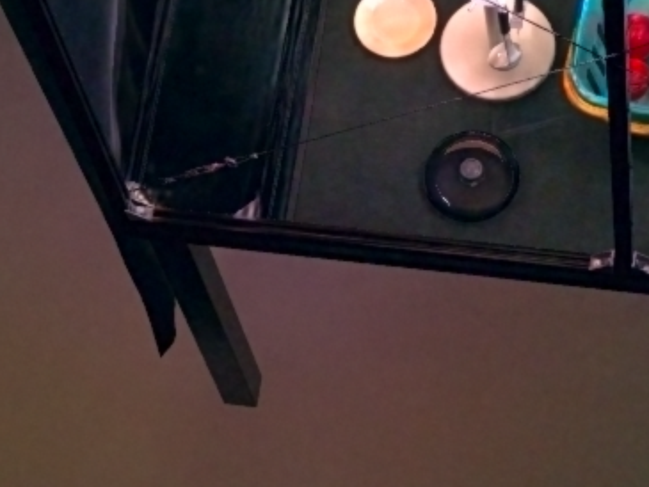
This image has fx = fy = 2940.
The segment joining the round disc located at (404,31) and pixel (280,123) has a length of 0.2 m.
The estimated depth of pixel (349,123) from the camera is 3.6 m.
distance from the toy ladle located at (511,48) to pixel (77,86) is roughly 0.6 m
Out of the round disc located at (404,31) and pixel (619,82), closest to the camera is pixel (619,82).
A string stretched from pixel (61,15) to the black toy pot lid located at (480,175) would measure 0.6 m.
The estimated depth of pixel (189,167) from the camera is 3.6 m.
